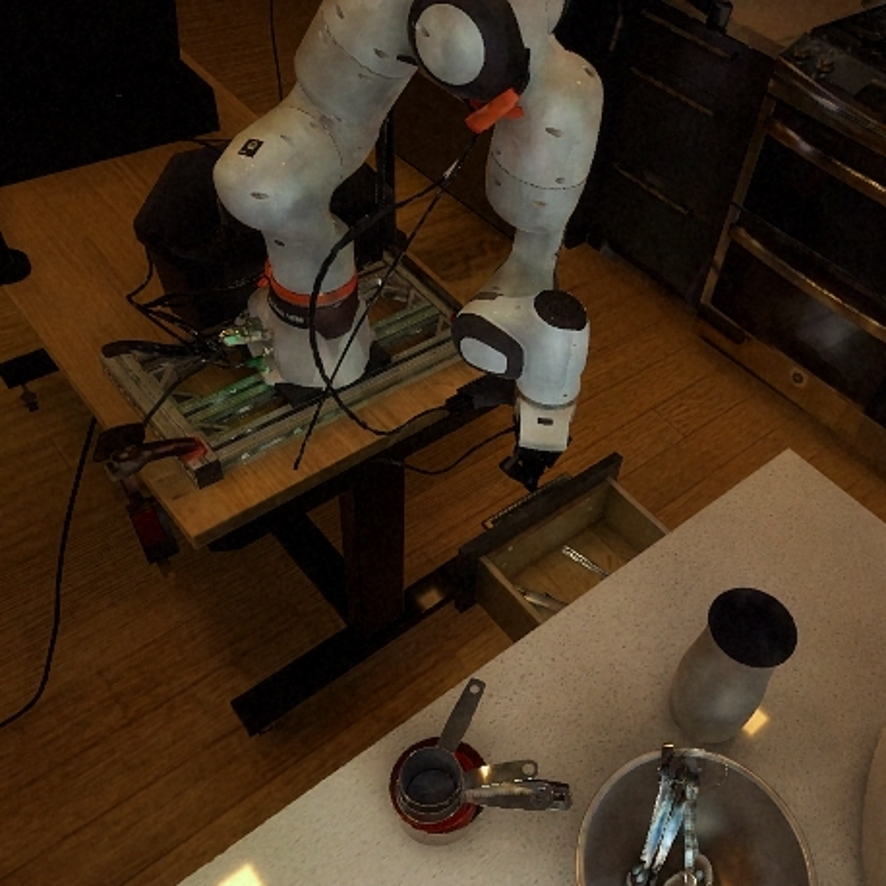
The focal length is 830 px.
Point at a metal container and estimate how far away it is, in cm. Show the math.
Position in the image: (710, 697)
Opposite edges: (691, 644), (767, 686)
Size in the image = √((767 − 691)² + (686 − 644)²) = 87 px
True size ≈ 7.6 cm
Distance from the camera = focal length × true size ÷ size in the image = 830 × 7.6 ÷ 87 = 72.5 cm
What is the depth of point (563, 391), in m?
1.092
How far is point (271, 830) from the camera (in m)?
0.713
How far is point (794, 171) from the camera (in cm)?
206.5
